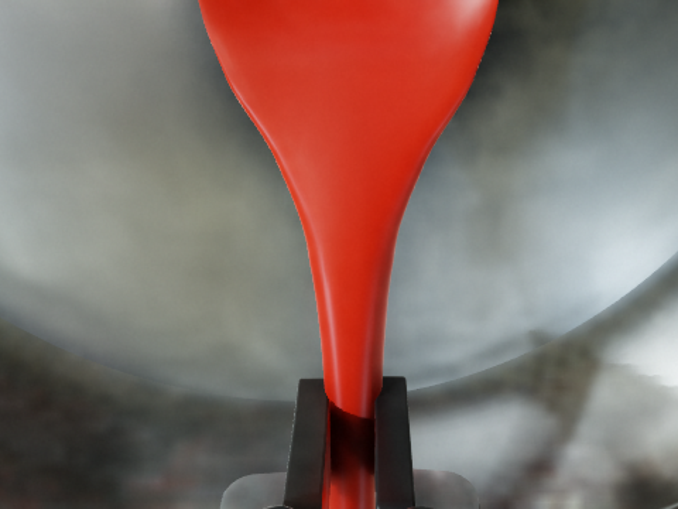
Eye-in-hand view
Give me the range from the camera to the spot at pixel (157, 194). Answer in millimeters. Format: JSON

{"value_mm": 162}

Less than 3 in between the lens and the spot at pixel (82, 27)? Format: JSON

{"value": false}

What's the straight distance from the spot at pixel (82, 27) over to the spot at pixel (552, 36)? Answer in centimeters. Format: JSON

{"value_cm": 9.8}

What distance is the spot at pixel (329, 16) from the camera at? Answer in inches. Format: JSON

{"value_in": 4.5}

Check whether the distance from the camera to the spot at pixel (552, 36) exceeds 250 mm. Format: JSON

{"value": false}

